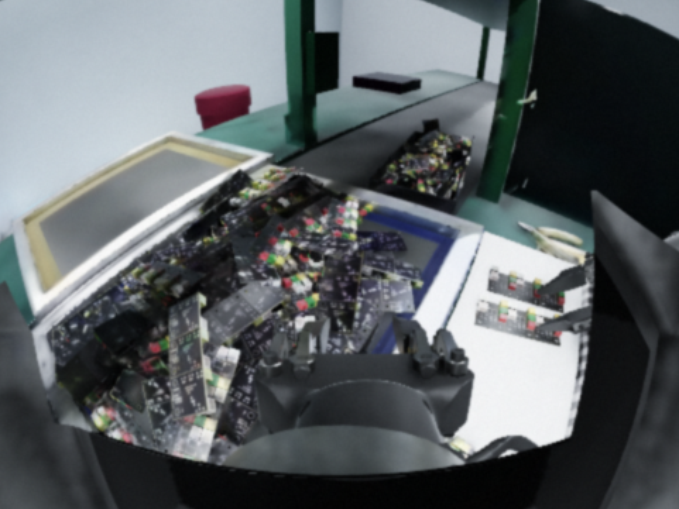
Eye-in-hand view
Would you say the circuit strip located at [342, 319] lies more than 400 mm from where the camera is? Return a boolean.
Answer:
False
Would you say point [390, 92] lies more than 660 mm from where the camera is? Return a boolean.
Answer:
True
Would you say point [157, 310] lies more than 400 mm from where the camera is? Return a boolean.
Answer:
False
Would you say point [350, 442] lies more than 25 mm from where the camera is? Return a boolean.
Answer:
True
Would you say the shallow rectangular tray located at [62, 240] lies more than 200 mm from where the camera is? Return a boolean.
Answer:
True
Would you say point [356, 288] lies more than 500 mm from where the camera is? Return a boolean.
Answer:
False
